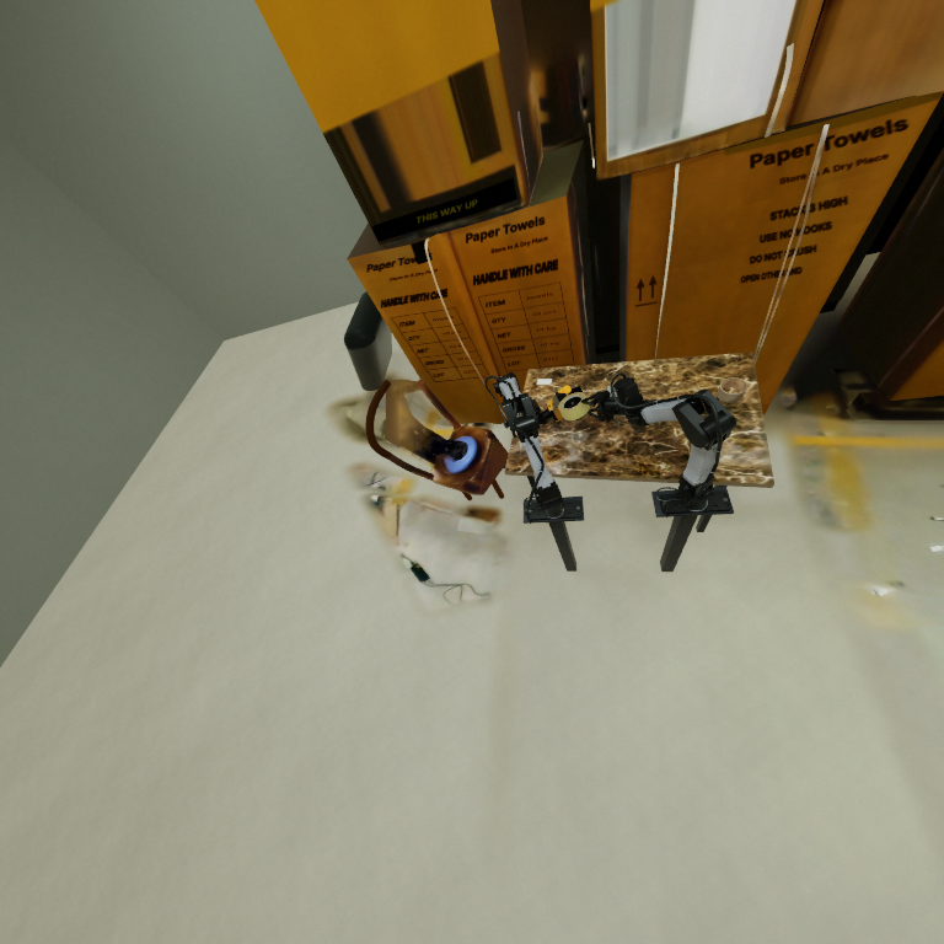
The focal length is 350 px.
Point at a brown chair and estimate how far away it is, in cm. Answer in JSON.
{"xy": [409, 438], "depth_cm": 210.9}
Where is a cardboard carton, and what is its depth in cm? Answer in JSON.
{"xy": [711, 245], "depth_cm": 132.0}
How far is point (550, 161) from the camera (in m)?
1.512
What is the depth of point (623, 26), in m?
0.926
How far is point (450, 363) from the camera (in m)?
2.143
